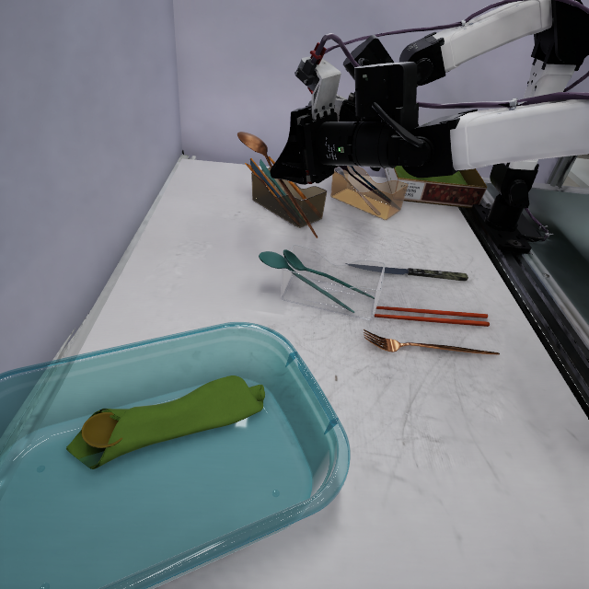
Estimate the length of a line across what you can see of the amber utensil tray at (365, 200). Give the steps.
Real size ≈ 17.0 cm
Edge pixels: (332, 179), (401, 204)
Apparent size = √((401 - 332)² + (204 - 179)²) = 73 px
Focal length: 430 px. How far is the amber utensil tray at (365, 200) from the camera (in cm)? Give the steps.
Distance = focal length · real size / apparent size = 430 · 17.0 / 73 = 100.1 cm
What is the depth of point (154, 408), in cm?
49.9
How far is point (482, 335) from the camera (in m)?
0.705
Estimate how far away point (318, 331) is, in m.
0.673
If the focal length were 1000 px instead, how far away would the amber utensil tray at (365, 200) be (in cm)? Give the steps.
Distance = focal length · real size / apparent size = 1000 · 17.0 / 73 = 232.9 cm
